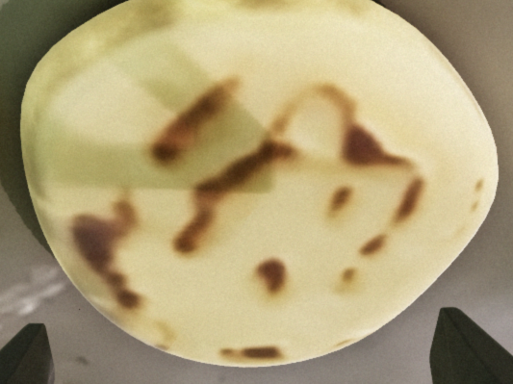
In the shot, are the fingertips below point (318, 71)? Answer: yep
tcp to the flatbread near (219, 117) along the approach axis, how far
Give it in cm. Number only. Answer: 3.6
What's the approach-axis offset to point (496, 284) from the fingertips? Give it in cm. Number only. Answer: 5.5
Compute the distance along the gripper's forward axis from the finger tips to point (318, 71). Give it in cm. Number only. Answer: 3.6
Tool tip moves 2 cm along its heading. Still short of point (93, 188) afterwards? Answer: yep
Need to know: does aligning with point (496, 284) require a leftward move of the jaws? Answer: nope
